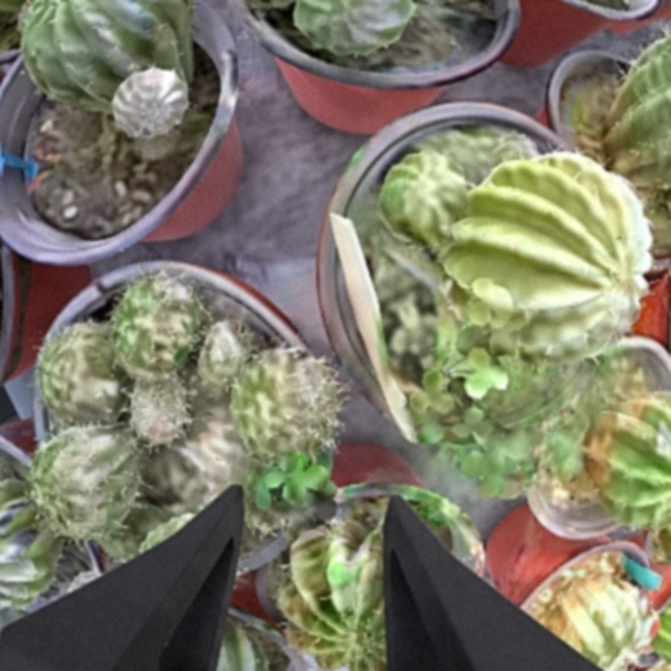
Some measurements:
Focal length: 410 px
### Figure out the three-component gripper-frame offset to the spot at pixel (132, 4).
left by 2.0 inches, up by 5.5 inches, forward by 0.9 inches

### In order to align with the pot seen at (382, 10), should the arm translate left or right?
right

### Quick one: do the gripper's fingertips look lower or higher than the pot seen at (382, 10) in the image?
lower

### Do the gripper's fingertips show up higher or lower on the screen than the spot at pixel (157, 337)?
lower

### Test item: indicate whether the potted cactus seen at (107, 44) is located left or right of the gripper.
left

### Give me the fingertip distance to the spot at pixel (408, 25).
6.6 inches

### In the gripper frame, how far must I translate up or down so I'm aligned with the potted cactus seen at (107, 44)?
up by 5.1 inches

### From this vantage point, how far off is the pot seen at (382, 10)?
3.2 inches

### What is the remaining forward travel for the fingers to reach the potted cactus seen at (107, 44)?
1.0 inches

